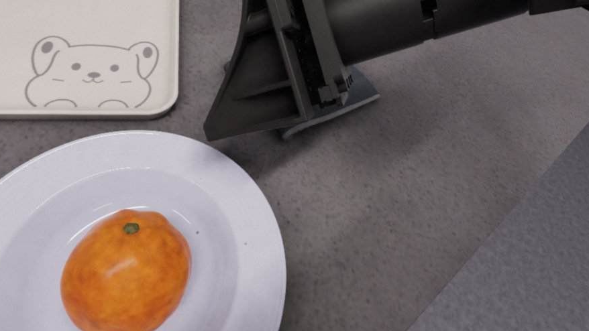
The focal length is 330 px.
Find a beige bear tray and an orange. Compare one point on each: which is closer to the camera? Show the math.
Beige bear tray: at (119, 27), depth ≈ 39.9 cm
Orange: at (125, 279), depth ≈ 18.2 cm
Compare the depths: 18.2 < 39.9
Closer to the camera: orange
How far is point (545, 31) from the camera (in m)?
0.658
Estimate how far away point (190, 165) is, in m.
0.282
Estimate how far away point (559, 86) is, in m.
0.549
